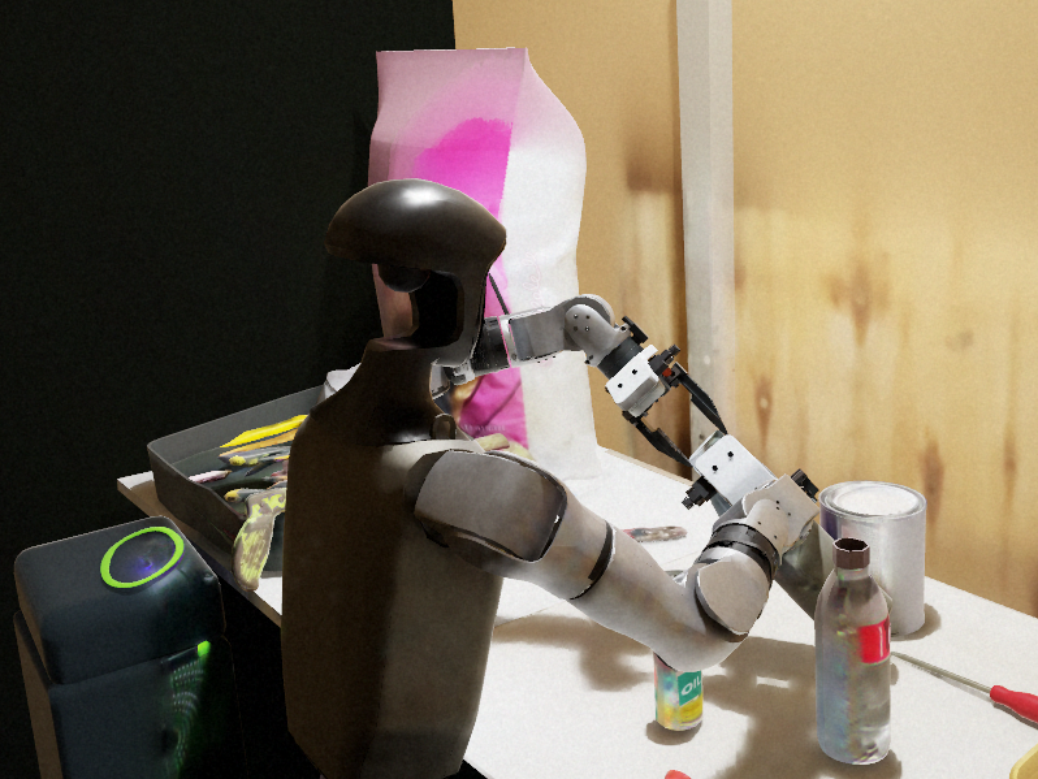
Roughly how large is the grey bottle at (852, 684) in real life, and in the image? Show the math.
Real span: about 19.9 cm
Opposite edges: (852, 537), (852, 764)
Apparent span = 764 - 537 = 227 px
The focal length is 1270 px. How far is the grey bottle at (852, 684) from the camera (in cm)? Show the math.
Depth = focal length * real span / apparent span = 1270 * 19.9 / 227 = 111.3 cm
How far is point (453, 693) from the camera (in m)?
0.986
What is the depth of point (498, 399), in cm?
172.4
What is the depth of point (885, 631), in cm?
108.9
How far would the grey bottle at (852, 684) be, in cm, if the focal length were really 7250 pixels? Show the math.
Depth = focal length * real span / apparent span = 7250 * 19.9 / 227 = 635.6 cm
